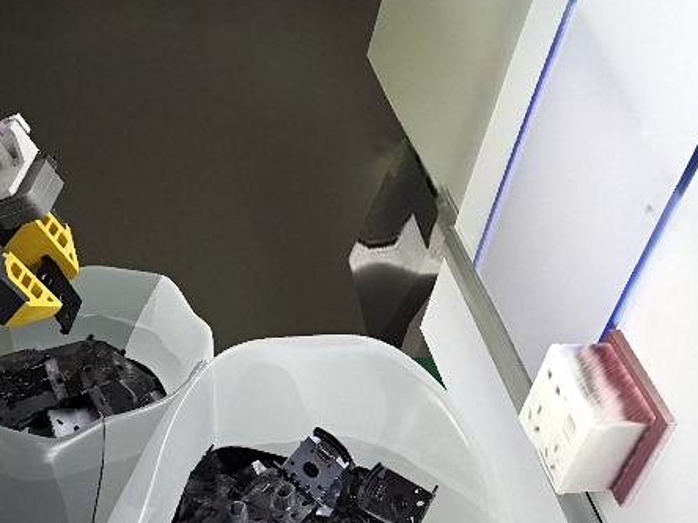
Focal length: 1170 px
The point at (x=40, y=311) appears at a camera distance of 86 cm.
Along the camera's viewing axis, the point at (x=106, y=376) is 93 cm out.
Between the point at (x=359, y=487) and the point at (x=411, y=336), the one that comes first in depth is the point at (x=359, y=487).
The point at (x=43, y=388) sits 93 cm from the camera.
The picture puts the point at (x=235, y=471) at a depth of 95 cm.
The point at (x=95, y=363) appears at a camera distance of 93 cm.
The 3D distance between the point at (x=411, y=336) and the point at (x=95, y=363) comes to 59 cm.
